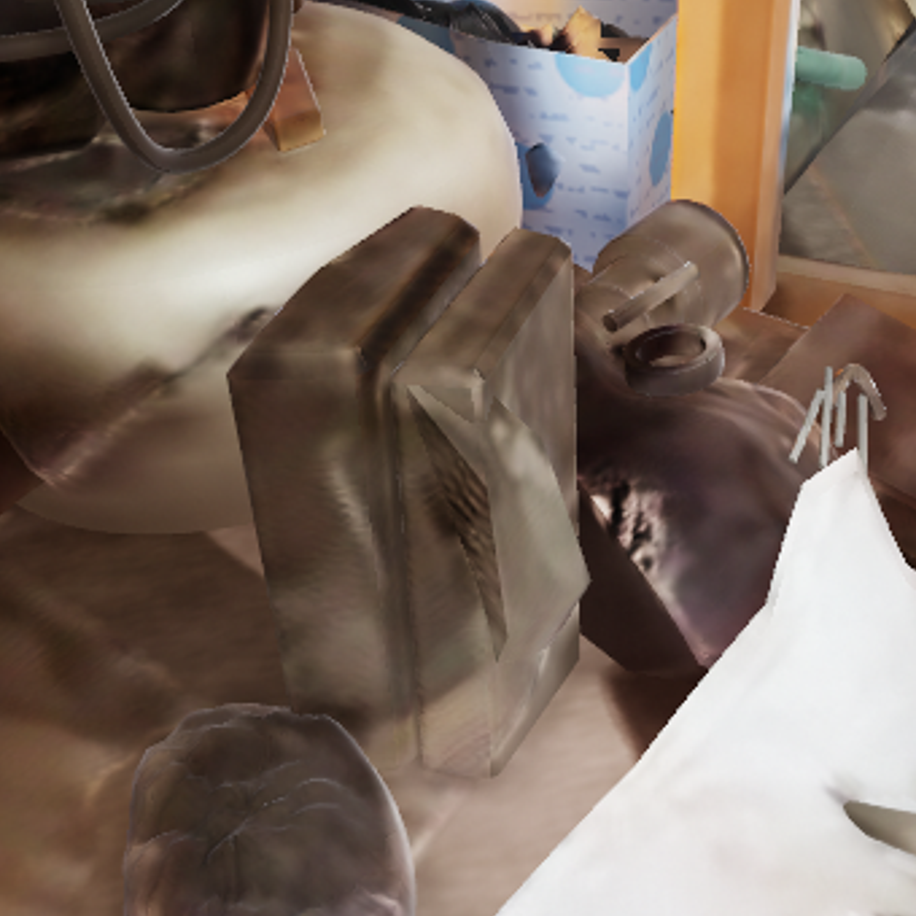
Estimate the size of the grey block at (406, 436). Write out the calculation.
True span ≈ 20.3 cm
Opposite edges: (393, 218), (427, 770)
Apparent span = √((427 - 393)² + (770 - 218)²) = 553 px
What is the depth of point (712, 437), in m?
0.628
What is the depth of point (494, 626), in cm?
56.4
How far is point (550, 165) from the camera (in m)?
0.892
